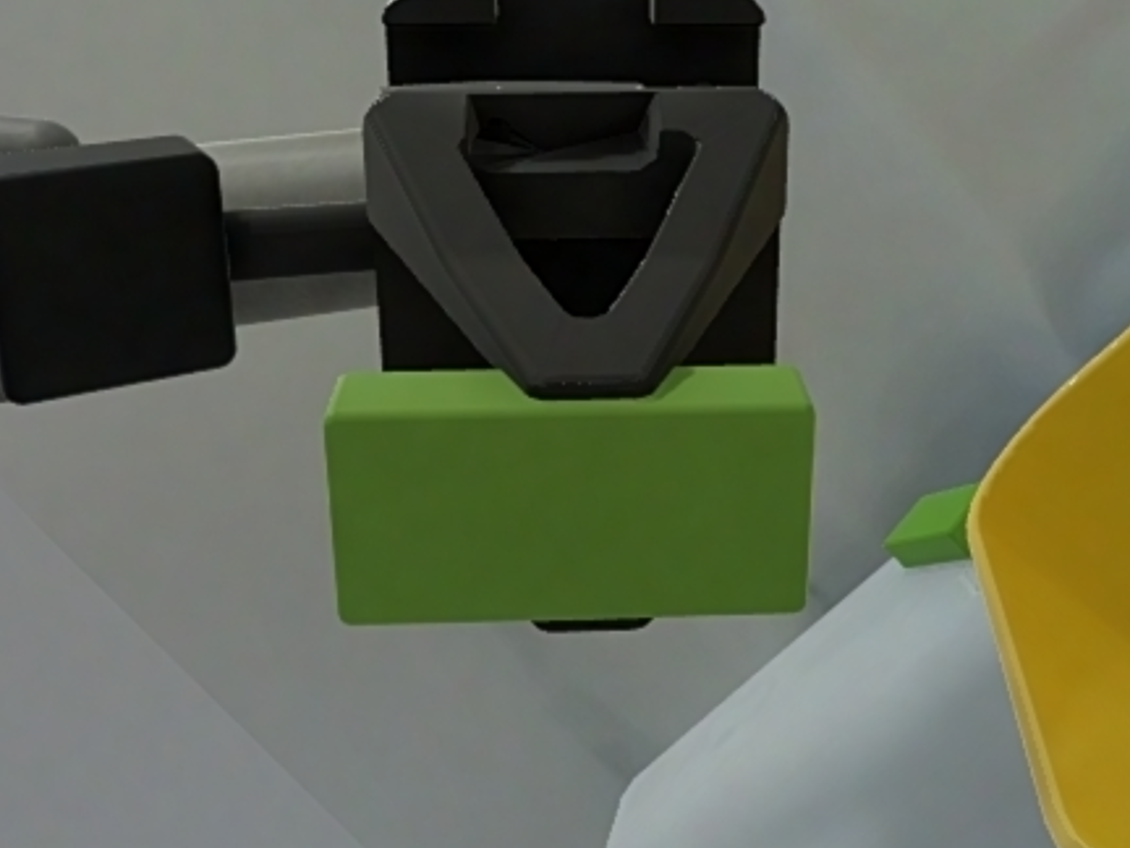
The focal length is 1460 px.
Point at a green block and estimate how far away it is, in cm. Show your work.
Pixel: (704, 503)
Edge pixels: (327, 499), (813, 490)
Apparent size = √((813 − 327)² + (499 − 490)²) = 486 px
True size ≈ 5.8 cm
Depth = focal length × true size ÷ apparent size = 1460 × 5.8 ÷ 486 = 17.4 cm
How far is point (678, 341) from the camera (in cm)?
18.5
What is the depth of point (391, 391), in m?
0.18
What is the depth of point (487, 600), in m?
0.18
